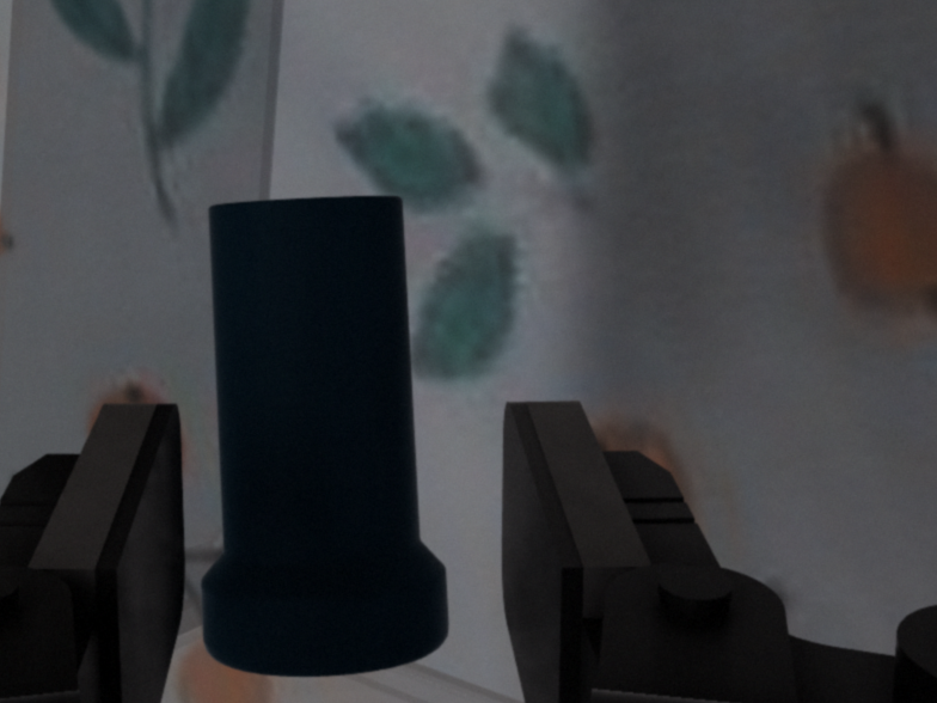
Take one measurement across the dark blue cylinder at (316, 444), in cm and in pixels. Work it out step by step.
Real size ≈ 4.8 cm
Edge pixels: (304, 198), (328, 676)
Size in the image = sqrt((328 - 304)^2 + (676 - 198)^2) = 479 px
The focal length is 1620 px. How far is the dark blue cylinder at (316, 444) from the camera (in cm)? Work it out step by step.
Depth = focal length * real size / size in the image = 1620 * 4.8 / 479 = 16.2 cm
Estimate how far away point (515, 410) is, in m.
0.149
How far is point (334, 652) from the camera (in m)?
0.163
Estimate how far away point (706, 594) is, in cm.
10.9
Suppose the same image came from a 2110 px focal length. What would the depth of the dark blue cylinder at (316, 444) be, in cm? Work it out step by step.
Depth = focal length * real size / size in the image = 2110 * 4.8 / 479 = 21.1 cm
